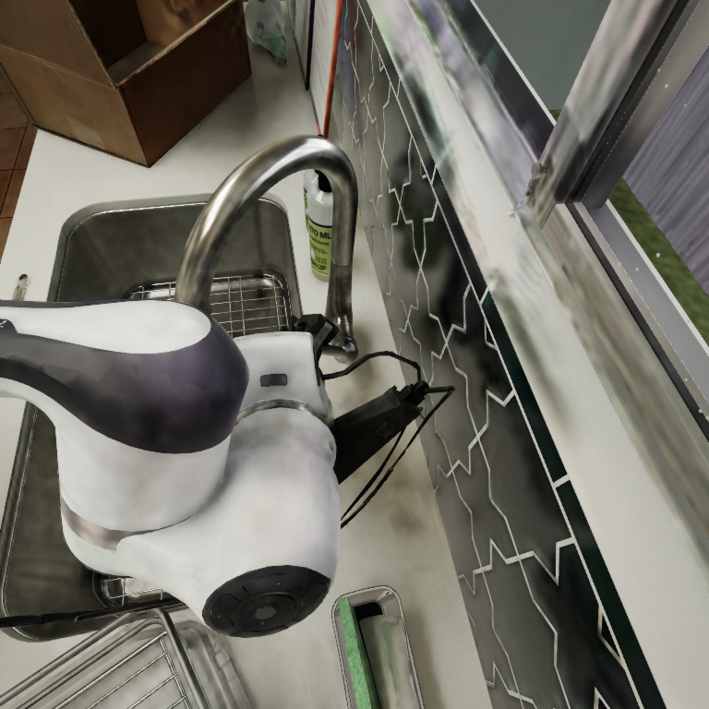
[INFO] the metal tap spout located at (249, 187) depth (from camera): 35cm
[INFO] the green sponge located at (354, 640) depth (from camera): 45cm
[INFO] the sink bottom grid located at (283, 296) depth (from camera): 104cm
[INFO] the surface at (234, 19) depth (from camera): 97cm
